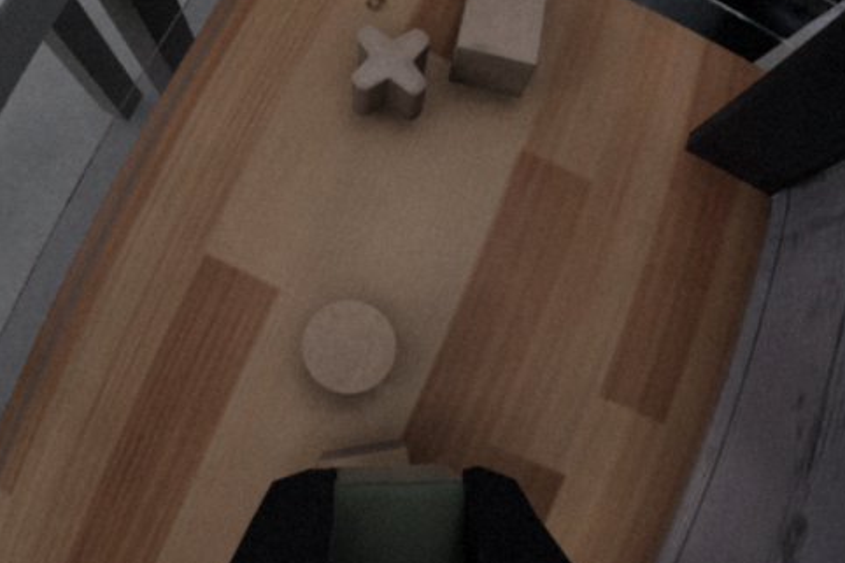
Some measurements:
Q: What is the lateral distance, with direction, from the gripper tips to the plain wooden cylinder?
A: Left 0.6 cm
Q: From this vantage point, how far off is the plain wooden cylinder?
A: 20.3 cm
